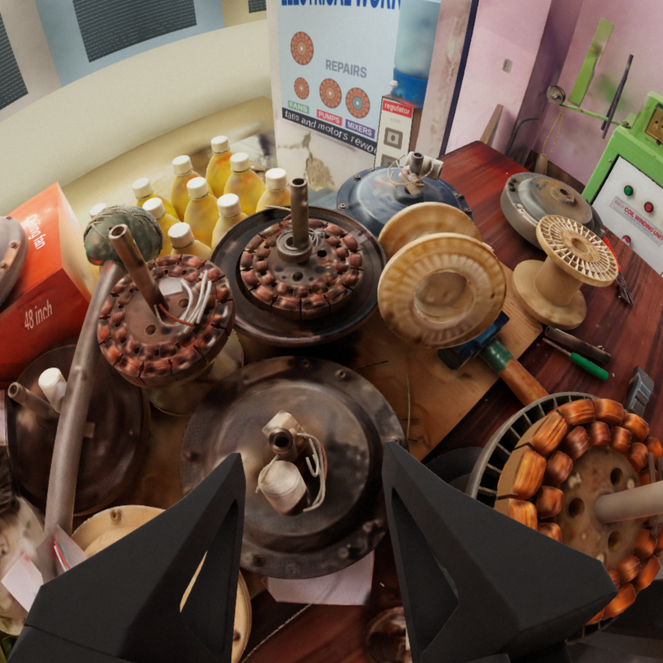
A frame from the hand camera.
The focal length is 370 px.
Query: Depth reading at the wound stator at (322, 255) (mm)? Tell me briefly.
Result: It's about 365mm away.
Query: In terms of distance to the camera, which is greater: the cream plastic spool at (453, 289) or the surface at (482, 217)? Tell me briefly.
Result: The surface at (482, 217) is deeper.
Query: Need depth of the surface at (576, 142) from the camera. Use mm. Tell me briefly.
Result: Roughly 1079mm.
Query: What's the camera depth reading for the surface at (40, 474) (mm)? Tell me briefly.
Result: I'd say 246mm.
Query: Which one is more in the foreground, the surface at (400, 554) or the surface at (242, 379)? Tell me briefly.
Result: The surface at (400, 554) is closest.
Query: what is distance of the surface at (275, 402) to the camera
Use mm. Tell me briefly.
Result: 284mm or so.
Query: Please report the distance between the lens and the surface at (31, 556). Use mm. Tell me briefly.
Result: That's 205mm.
